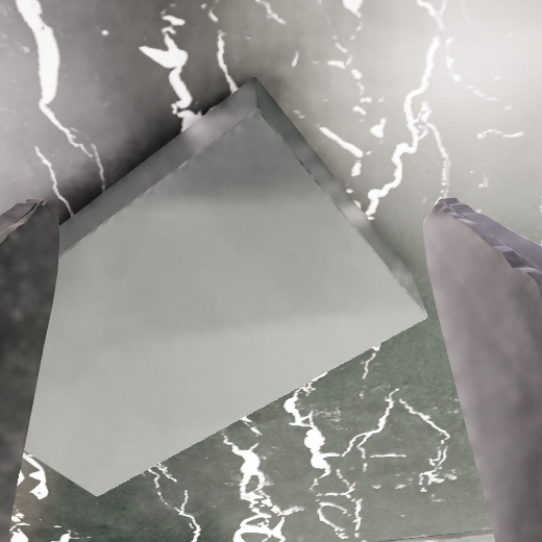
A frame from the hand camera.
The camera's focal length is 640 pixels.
lens-to-point at [517, 105] distance:
0.206 m
sensor-to-point at [273, 113] distance:
0.186 m
depth at the point at [298, 222]:
0.195 m
true distance the point at [273, 113] to the point at [517, 105]:
0.081 m
nearest pick (the point at [154, 524], the point at [66, 259]):
the point at [66, 259]
depth of the point at [121, 196]:
0.198 m
distance between the point at [66, 259] and the point at [391, 530]:
0.241 m
the point at [154, 524] to the point at [121, 196] dist:
0.207 m
